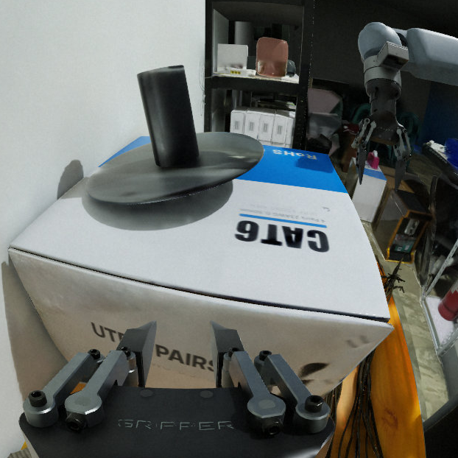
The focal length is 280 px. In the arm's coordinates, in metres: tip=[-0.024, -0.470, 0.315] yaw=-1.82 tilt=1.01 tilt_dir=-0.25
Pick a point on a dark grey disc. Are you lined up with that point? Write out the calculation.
Dark grey disc: pixel (176, 168)
Where the gripper would land if it went straight down: (186, 425)
Gap right in the picture ~ -0.012 m
Gap up in the picture ~ 0.197 m
Picture right, in the arm's axes = (cos(yaw), sin(yaw)) = (cos(-1.82), sin(-1.82)) = (-0.247, -0.969)
Picture up, in the arm's axes = (-sin(yaw), cos(yaw)) = (0.969, -0.247)
Move = gap right * picture right + gap up * picture up = -0.012 * (-0.247, -0.969) + 0.197 * (0.969, -0.247) = (0.194, -0.037) m
Target = tip + move = (-0.024, -0.470) + (0.194, -0.037) = (0.170, -0.507) m
Distance to move = sqrt(0.194**2 + (-0.037)**2) = 0.197 m
Lined up (within 0.02 m)? 0.197 >= 0.02, so no
